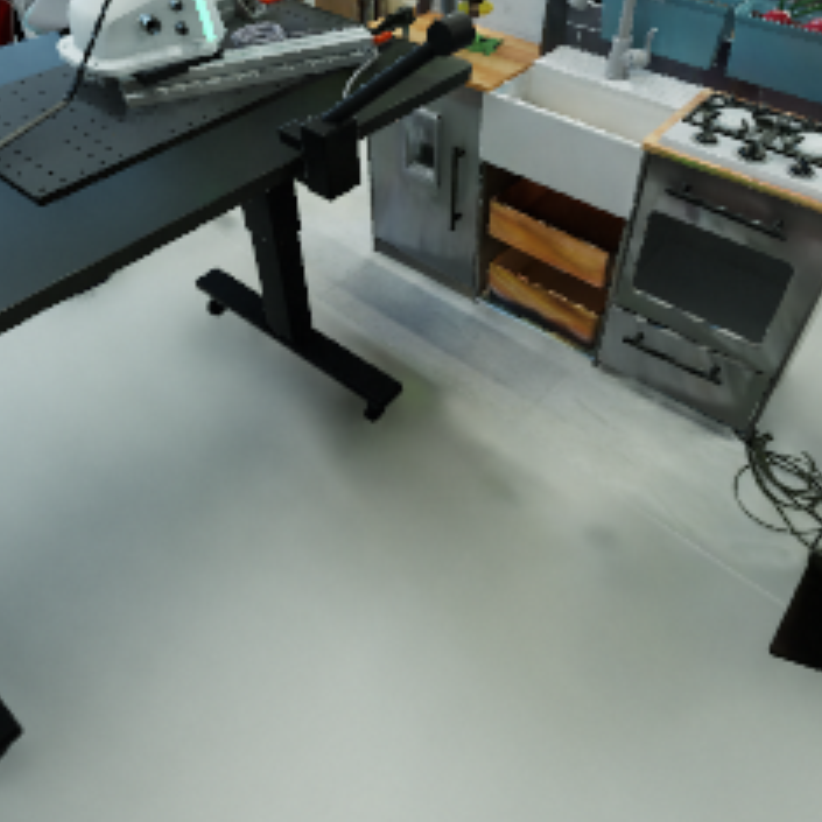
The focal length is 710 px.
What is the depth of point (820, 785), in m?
1.003
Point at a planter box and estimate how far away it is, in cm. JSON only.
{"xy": [711, 12], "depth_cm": 126.3}
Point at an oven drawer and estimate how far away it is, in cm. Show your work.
Location: (666, 362)
Endpoints: (605, 329), (758, 405)
Size in pixels = √((758 - 605)² + (405 - 329)²) = 171 px
True size ≈ 33.1 cm
Depth = focal length · true size / size in pixels = 710 · 33.1 / 171 = 137.4 cm
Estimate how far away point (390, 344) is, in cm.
164.4
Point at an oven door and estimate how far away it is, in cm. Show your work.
Location: (687, 264)
Endpoints: (633, 235), (811, 299)
Size in pixels = √((811 - 633)² + (299 - 235)²) = 189 px
True size ≈ 32.5 cm
Depth = focal length · true size / size in pixels = 710 · 32.5 / 189 = 122.1 cm
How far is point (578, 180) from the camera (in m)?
1.344
